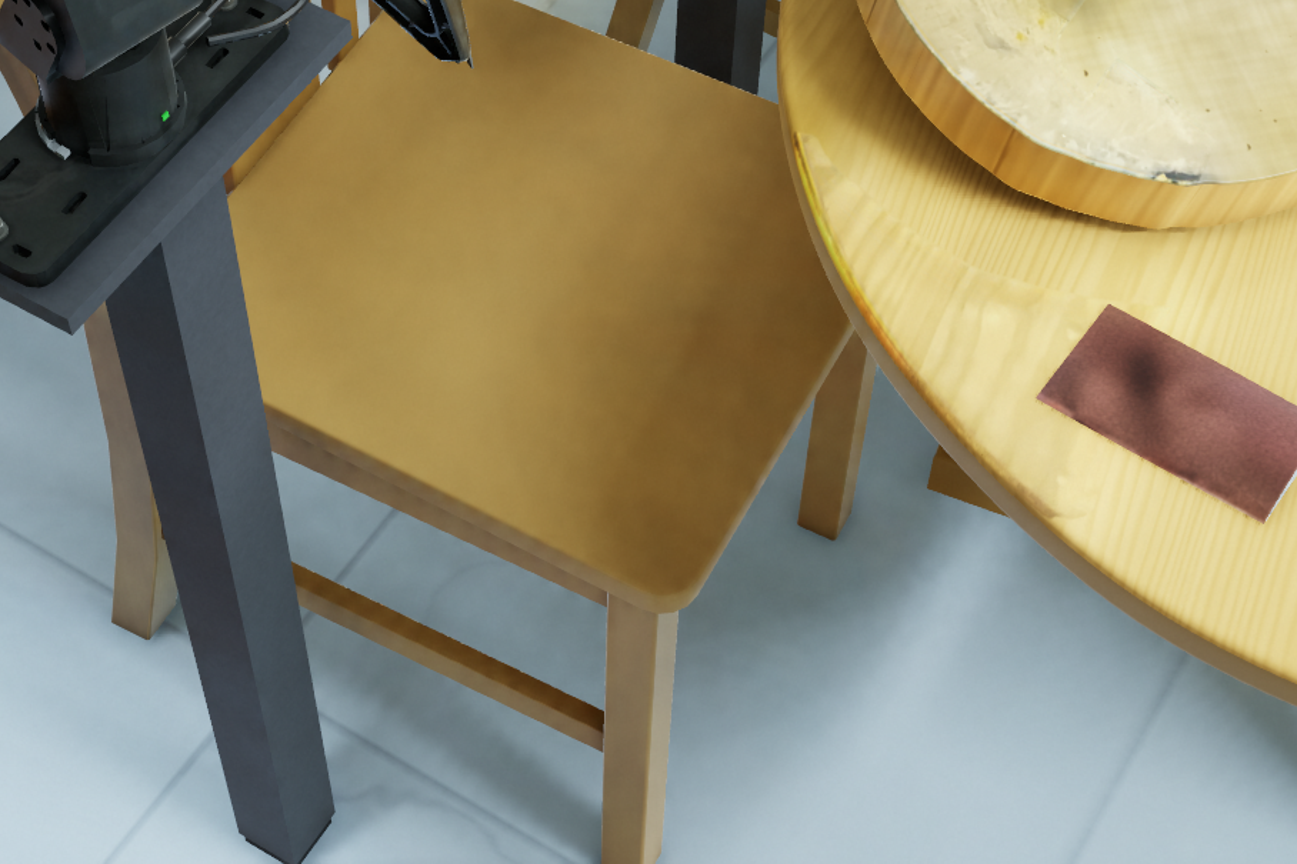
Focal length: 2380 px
Q: Longest side of the brown sandpaper sheet located at (1196, 417) — how long in mm? Reply in plain English.
A: I'd put the brown sandpaper sheet located at (1196, 417) at 117 millimeters.
Q: distance from camera to the brown sandpaper sheet located at (1196, 417) in mm? Reply in plain English.
A: Close to 1072 millimeters.
